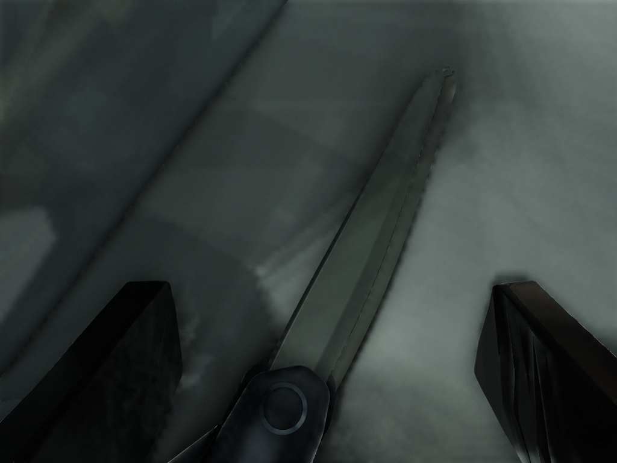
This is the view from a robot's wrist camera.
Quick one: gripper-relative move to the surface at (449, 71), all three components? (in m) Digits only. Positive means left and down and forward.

(-0.036, -0.043, 0.054)

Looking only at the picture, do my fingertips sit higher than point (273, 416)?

yes

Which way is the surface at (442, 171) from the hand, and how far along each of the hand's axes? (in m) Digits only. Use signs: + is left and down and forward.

(-0.030, -0.020, 0.033)

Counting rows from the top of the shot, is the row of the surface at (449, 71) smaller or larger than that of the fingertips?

smaller

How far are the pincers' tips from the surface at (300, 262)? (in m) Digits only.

0.018

